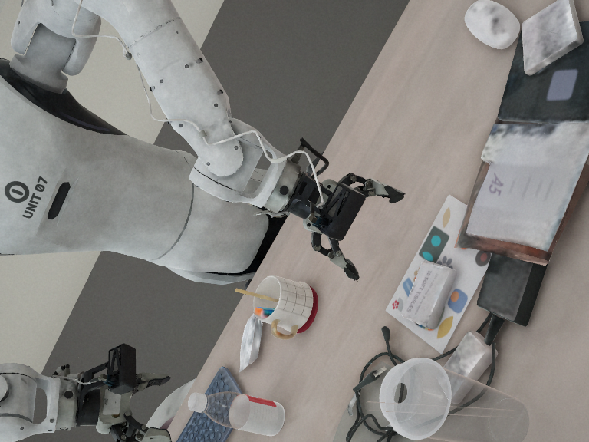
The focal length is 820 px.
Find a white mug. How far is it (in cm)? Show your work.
Position in the image: (287, 312)
Edge pixels: (253, 299), (309, 316)
Size in the image = sqrt((309 - 253)**2 + (316 - 299)**2) = 59 px
Real size ~ 10.6 cm
Distance = focal length * real size / size in the image = 820 * 10.6 / 59 = 147.3 cm
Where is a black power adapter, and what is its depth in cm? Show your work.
Position in the image: (514, 301)
Edge pixels: (479, 292), (532, 309)
Size in the image = sqrt((532 - 479)**2 + (309 - 292)**2) = 56 px
Real size ~ 7.6 cm
Distance = focal length * real size / size in the image = 820 * 7.6 / 56 = 111.3 cm
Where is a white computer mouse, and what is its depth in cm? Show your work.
Position in the image: (501, 34)
Edge pixels: (480, 40), (503, 6)
Size in the image = sqrt((503 - 480)**2 + (40 - 6)**2) = 41 px
Real size ~ 6.1 cm
Distance = focal length * real size / size in the image = 820 * 6.1 / 41 = 122.0 cm
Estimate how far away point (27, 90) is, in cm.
131.1
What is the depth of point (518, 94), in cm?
119.9
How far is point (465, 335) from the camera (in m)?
1.120
